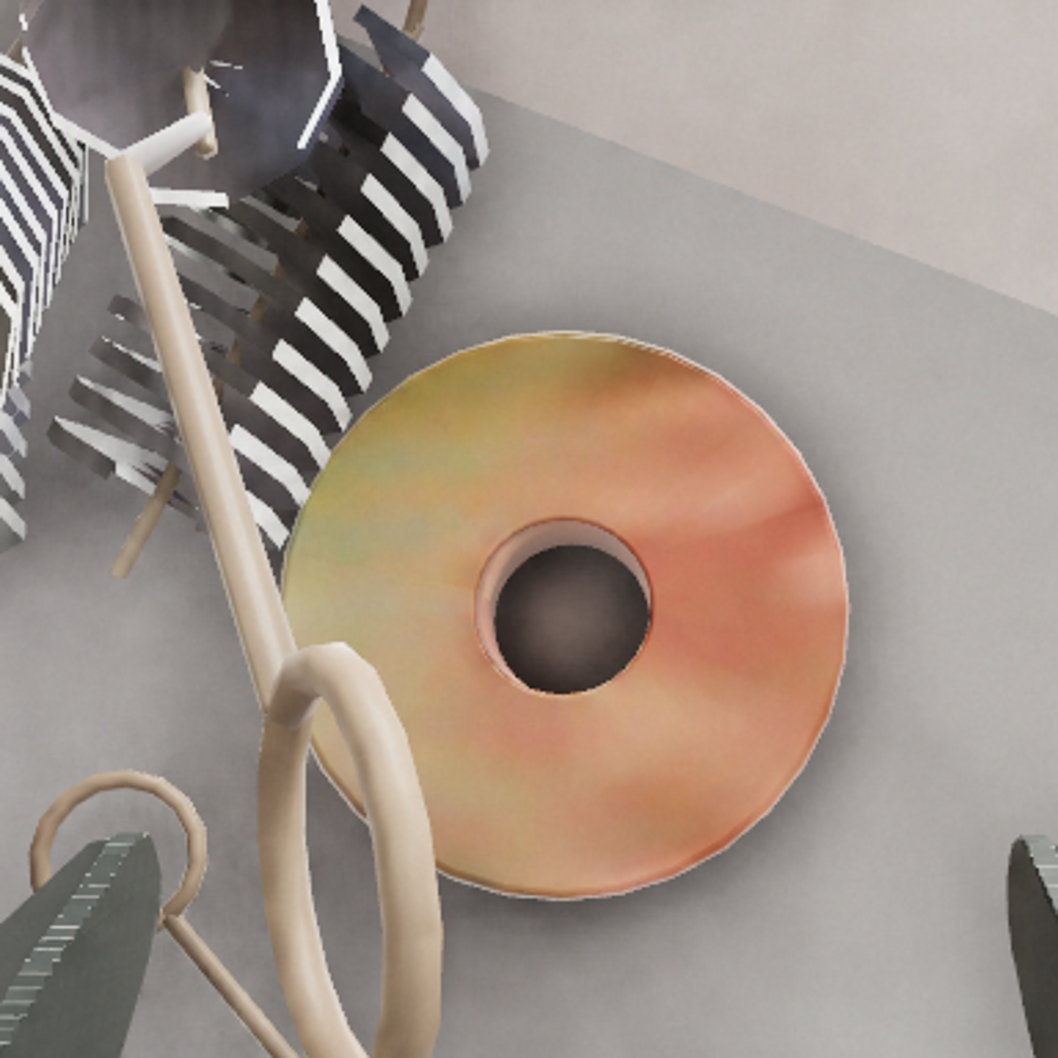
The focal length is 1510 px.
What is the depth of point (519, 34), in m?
0.134
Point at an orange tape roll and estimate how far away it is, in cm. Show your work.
Position in the image: (714, 557)
Edges: (432, 367), (732, 842)
Size in the image = √((732 - 432)² + (842 - 367)²) = 562 px
Physical size ≈ 4.4 cm
Distance = focal length · physical size / size in the image = 1510 · 4.4 / 562 = 11.8 cm
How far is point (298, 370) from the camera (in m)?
0.110
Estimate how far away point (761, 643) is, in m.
0.117
